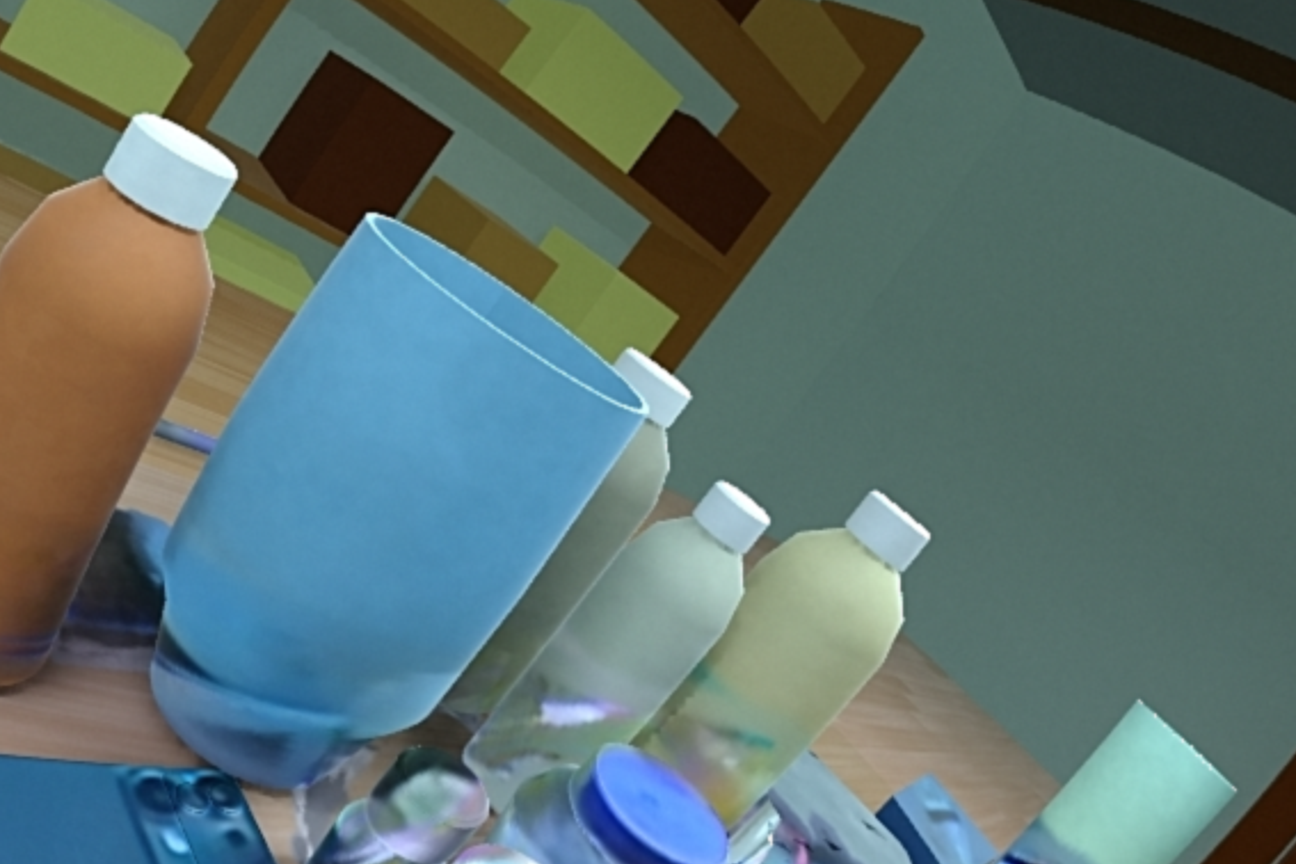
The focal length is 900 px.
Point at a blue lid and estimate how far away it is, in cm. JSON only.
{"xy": [652, 817], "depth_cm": 34.6}
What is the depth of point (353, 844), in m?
0.28
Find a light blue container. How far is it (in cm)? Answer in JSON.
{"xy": [449, 435], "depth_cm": 27.5}
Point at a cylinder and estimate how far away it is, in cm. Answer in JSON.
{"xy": [1084, 835], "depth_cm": 56.4}
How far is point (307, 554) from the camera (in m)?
0.28
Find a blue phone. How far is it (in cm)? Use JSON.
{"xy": [67, 846], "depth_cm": 23.6}
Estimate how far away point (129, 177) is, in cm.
23.4
